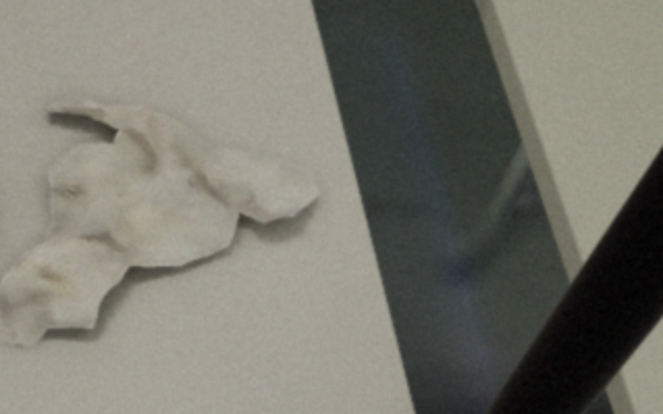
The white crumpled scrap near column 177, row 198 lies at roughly 0.807 m from the camera.
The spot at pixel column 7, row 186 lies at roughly 0.806 m from the camera.
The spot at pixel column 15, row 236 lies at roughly 0.786 m from the camera.
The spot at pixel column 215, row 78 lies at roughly 0.890 m from the camera.
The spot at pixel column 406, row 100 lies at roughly 1.932 m from the camera.
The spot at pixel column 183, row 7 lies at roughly 0.921 m from the camera.
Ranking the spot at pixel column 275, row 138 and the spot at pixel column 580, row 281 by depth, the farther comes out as the spot at pixel column 275, row 138.
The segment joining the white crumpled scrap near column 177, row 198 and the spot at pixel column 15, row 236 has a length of 0.101 m.
